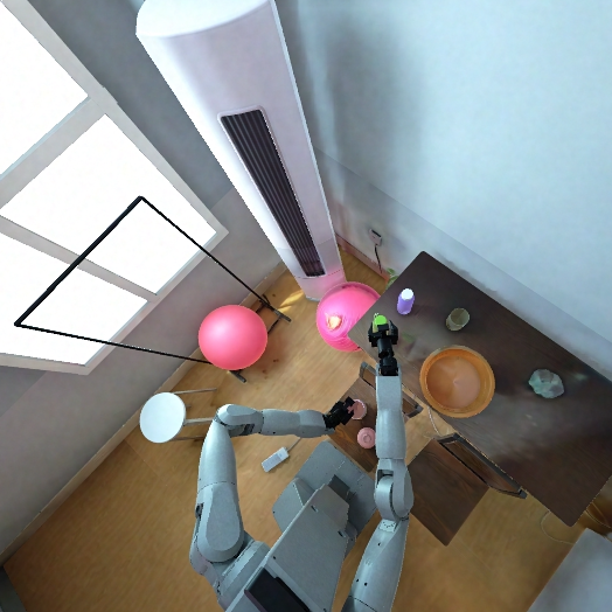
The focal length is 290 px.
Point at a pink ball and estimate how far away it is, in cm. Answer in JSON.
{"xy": [223, 329], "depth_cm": 187.8}
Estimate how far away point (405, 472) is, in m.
0.932
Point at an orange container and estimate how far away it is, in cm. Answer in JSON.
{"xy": [456, 374], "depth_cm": 128.3}
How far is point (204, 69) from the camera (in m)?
0.743
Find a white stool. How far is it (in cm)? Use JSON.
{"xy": [161, 409], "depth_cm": 180.8}
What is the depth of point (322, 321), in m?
1.894
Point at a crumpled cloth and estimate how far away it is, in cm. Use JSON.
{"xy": [551, 383], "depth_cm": 123.7}
